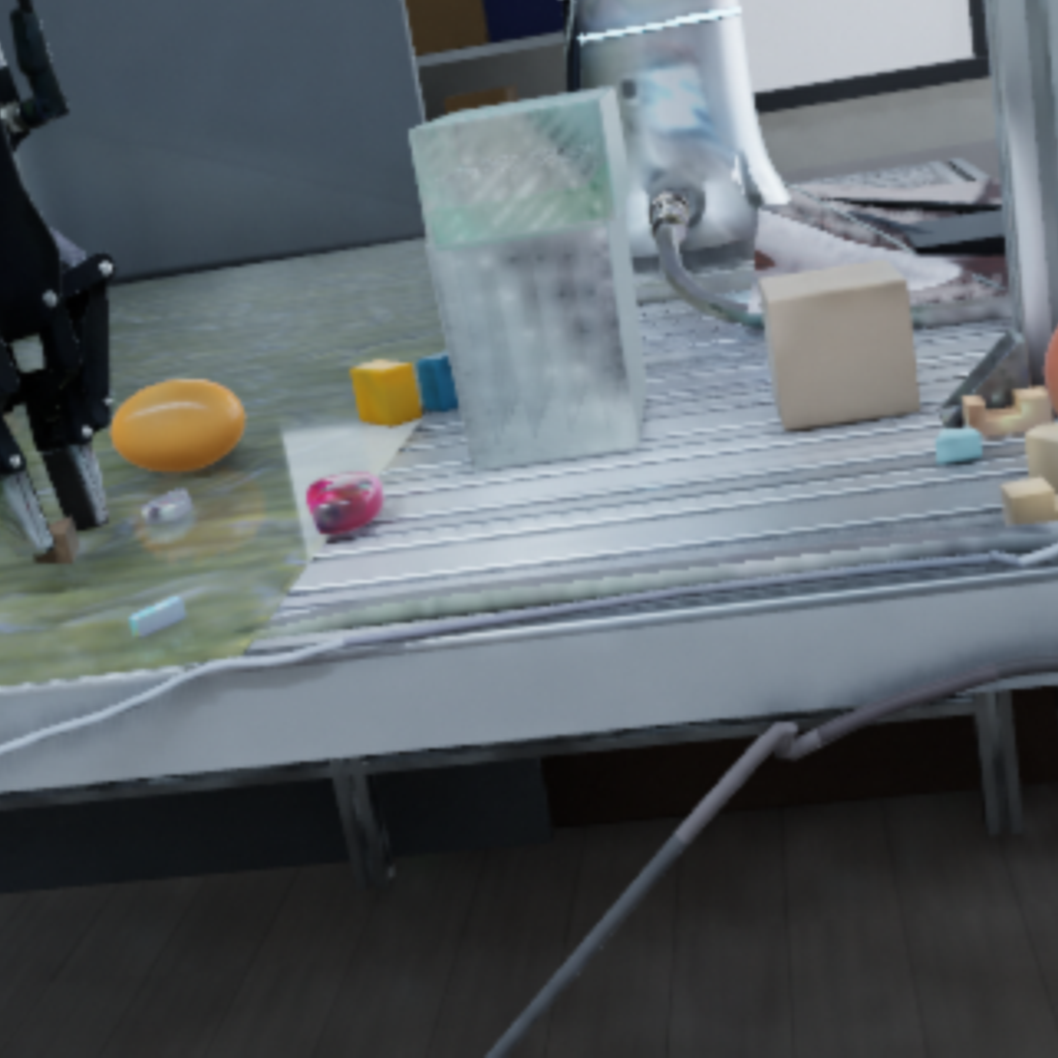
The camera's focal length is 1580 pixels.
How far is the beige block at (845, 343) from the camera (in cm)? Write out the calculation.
True size ≈ 6.3 cm
Edges: (768, 355), (912, 334)
Size in pixels = √((912 − 768)² + (355 − 334)²) = 146 px
Depth = focal length × true size / size in pixels = 1580 × 6.3 / 146 = 68.2 cm
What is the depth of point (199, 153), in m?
1.734
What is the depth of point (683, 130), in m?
1.095
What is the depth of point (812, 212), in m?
1.127
